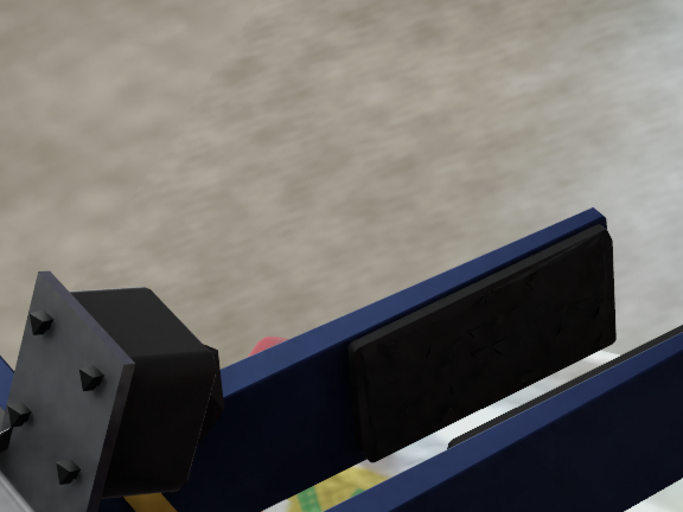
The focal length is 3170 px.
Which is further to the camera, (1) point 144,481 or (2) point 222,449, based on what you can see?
(2) point 222,449

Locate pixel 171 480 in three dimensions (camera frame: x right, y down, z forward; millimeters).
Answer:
(-25, 33, 471)

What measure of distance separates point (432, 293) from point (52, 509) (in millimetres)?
84

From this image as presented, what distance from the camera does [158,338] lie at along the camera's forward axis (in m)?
0.464

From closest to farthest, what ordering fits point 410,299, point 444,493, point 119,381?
1. point 119,381
2. point 444,493
3. point 410,299

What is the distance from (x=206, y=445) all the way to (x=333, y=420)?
0.95 inches

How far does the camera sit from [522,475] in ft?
1.628

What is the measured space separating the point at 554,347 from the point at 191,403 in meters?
0.095

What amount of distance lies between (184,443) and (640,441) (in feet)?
0.269

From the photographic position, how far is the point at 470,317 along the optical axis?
525mm

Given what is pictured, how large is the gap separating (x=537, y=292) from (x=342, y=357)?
0.037 meters

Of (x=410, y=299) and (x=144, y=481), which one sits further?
(x=410, y=299)

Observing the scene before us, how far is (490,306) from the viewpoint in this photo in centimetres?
52.6

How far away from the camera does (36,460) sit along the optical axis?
473 mm

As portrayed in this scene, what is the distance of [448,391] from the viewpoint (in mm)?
531

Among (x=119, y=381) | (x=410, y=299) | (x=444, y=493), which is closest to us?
(x=119, y=381)

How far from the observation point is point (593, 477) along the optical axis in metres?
0.506

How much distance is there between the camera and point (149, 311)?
471mm

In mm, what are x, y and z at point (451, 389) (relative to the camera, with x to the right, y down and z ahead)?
(18, 22, 531)

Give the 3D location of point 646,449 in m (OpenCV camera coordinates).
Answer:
(0.049, 0.031, 0.511)

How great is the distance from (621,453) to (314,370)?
0.051 m

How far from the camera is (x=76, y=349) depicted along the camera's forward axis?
1.516 feet
